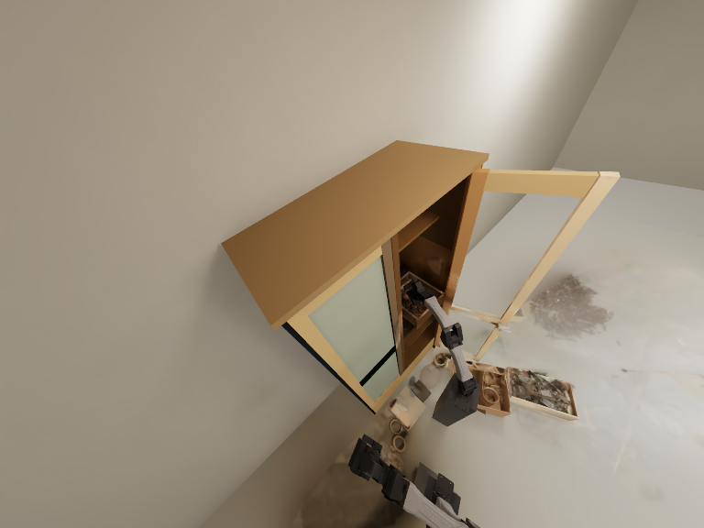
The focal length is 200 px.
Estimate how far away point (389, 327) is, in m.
1.148
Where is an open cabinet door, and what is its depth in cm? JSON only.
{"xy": [497, 269], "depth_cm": 108.9}
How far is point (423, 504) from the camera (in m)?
0.634
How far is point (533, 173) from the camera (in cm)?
71.3
